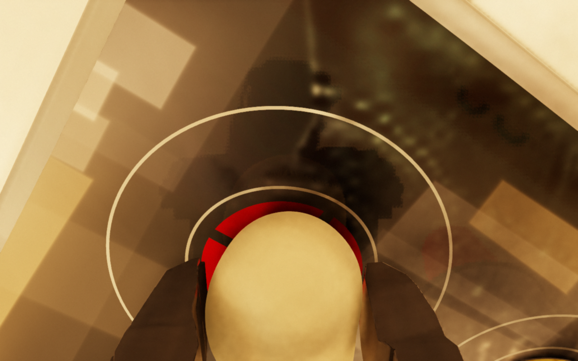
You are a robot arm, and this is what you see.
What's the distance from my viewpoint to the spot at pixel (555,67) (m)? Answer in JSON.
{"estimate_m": 0.130}

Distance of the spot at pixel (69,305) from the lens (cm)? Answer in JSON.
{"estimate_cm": 16.1}

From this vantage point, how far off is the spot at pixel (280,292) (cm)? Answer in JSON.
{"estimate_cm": 11.6}

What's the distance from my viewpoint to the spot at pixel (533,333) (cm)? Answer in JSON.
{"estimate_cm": 16.8}

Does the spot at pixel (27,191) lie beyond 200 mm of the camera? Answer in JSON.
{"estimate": false}

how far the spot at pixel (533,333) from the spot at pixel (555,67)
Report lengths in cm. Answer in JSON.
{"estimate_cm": 9.2}

